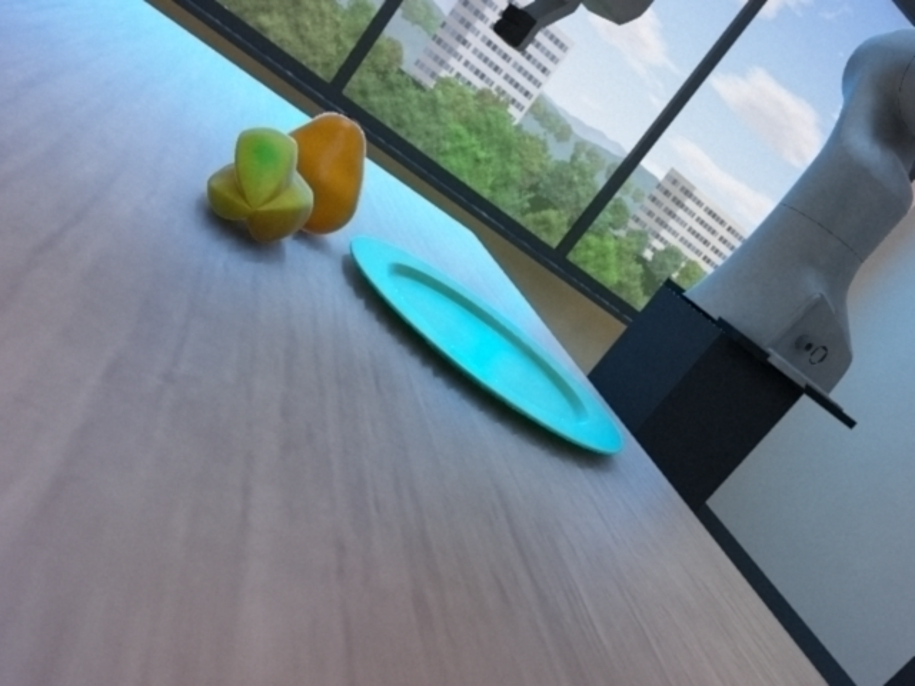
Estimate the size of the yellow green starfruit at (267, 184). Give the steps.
Real size ≈ 5.3 cm
Edges: (234, 162), (310, 214)
Size in pixels = √((310 − 234)² + (214 − 162)²) = 92 px
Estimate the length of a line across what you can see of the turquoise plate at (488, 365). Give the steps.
Real size ≈ 23.7 cm
Edges: (351, 239), (618, 452)
Size in pixels = √((618 − 351)² + (452 − 239)²) = 342 px
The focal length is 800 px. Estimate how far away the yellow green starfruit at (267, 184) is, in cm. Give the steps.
Distance = focal length × real size / size in pixels = 800 × 5.3 / 92 = 46.1 cm
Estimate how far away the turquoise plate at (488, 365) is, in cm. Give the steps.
Distance = focal length × real size / size in pixels = 800 × 23.7 / 342 = 55.4 cm
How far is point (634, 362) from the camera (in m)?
0.909
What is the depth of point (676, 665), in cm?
34.2
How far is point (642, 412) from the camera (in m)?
0.853
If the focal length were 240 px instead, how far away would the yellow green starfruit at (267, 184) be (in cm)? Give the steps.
Distance = focal length × real size / size in pixels = 240 × 5.3 / 92 = 13.8 cm
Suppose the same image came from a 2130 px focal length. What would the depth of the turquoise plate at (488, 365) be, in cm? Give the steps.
Distance = focal length × real size / size in pixels = 2130 × 23.7 / 342 = 147.6 cm
